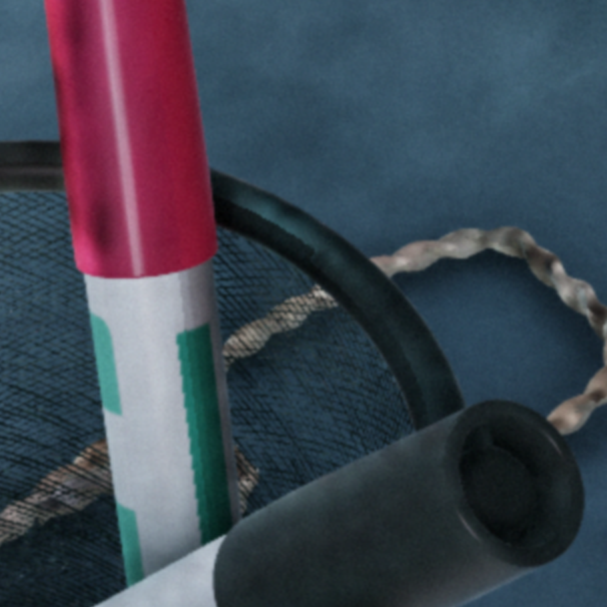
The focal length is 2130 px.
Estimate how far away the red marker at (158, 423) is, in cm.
23.9
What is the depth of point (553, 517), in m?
0.177
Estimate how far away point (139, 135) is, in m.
0.215
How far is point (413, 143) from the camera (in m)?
0.376
